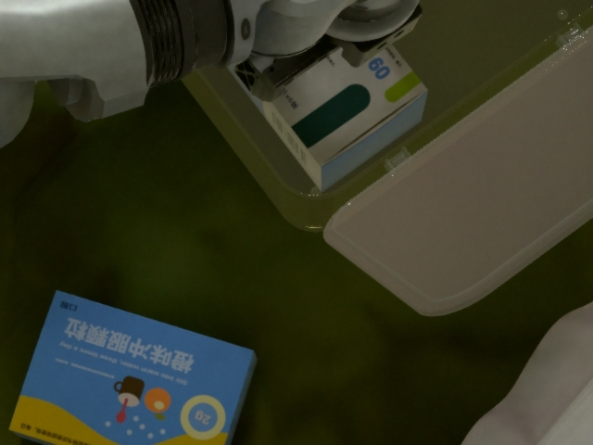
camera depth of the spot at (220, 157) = 95.3 cm
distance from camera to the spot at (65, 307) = 89.8 cm
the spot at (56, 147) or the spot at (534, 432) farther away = The spot at (56, 147)
